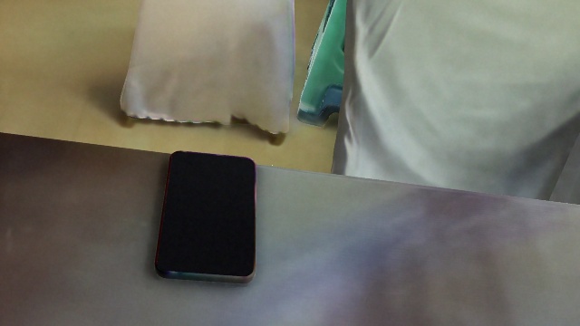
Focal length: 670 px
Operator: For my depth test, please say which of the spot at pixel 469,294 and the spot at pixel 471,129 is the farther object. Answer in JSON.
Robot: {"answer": "spot at pixel 471,129"}
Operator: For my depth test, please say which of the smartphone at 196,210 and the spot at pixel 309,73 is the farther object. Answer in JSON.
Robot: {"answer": "spot at pixel 309,73"}
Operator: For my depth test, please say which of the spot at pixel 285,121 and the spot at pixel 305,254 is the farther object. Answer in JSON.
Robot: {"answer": "spot at pixel 285,121"}
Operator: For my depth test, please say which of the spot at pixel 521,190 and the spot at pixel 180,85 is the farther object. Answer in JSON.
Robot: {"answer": "spot at pixel 180,85"}
